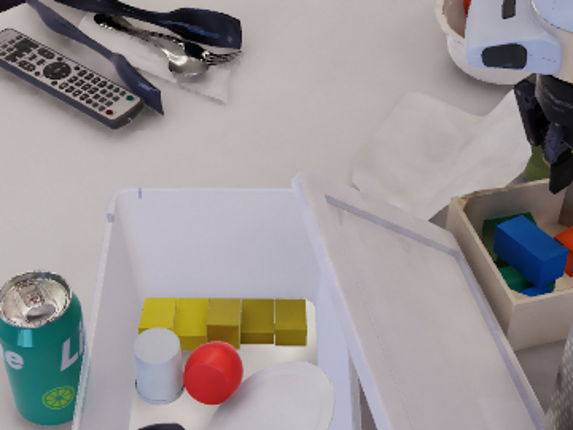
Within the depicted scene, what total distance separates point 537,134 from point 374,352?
0.850 ft

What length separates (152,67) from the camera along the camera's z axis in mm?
1187

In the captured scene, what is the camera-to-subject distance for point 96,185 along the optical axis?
1.054 meters

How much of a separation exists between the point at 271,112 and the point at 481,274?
1.063 ft

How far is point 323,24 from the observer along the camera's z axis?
1.259 m

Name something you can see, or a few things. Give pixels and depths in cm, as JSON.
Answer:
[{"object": "remote control", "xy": [80, 82], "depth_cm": 113.4}, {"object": "toy plate", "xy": [280, 408], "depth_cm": 82.0}, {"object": "white tub lid", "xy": [489, 416], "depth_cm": 79.4}, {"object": "yellow block", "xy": [290, 322], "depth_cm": 90.5}, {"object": "green soda can", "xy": [37, 317], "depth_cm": 77.6}]

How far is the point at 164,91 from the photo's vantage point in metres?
1.162

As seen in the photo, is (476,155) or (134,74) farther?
(134,74)

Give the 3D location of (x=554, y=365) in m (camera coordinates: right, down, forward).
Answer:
(0.223, 0.125, 0.905)

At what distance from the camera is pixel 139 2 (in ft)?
4.216

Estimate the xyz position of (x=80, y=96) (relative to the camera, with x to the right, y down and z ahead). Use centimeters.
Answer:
(-21.1, -12.2, 111.7)

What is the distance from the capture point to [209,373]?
84.0 centimetres

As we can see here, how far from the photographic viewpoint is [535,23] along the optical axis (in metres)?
0.735

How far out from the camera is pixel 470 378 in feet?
2.673

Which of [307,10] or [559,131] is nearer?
[559,131]

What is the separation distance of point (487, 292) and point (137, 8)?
21.32 inches

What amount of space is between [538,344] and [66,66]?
0.570 meters

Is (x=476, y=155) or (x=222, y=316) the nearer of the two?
(x=222, y=316)
